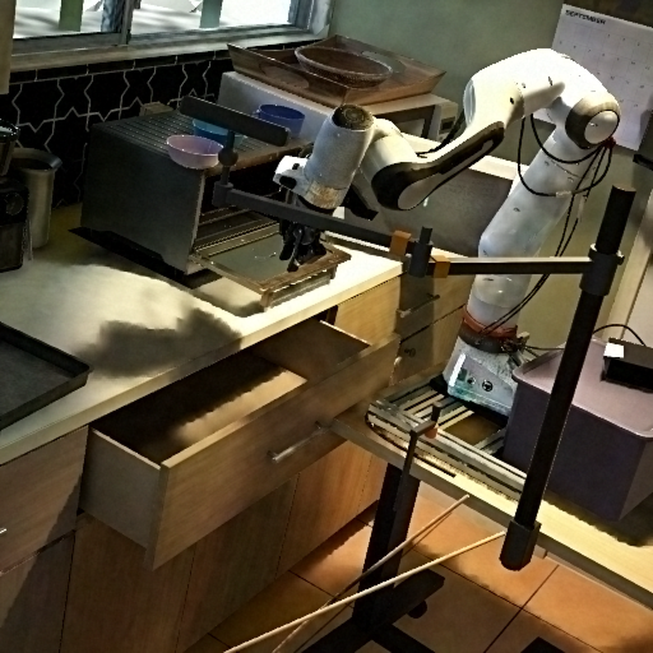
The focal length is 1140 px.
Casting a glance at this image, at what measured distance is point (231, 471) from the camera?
202.2 cm

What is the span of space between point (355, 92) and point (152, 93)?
488 millimetres

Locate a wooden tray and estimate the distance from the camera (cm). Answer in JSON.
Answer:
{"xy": [265, 69], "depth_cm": 289.6}

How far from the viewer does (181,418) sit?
2326 mm

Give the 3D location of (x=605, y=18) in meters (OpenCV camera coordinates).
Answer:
(0.702, -0.776, 2.874)

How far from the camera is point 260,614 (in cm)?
291.7

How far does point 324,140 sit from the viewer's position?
6.400 feet

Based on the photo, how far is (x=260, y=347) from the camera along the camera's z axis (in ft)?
8.647

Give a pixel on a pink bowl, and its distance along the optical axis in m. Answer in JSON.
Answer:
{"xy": [198, 147], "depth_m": 2.321}

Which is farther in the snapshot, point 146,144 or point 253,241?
point 253,241

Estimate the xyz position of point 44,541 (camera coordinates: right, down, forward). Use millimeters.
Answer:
(-474, 361, 1914)

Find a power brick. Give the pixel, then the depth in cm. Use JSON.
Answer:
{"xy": [628, 357], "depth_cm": 224.9}

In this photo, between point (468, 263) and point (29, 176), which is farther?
point (29, 176)

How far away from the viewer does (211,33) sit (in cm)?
304.3

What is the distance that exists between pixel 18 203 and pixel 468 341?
3.103ft

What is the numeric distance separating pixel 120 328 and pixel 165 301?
0.166m

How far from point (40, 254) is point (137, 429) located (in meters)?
0.429

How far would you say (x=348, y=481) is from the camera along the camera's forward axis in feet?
9.941

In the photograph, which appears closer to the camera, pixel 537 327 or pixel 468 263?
pixel 468 263

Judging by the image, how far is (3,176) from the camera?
2.231m
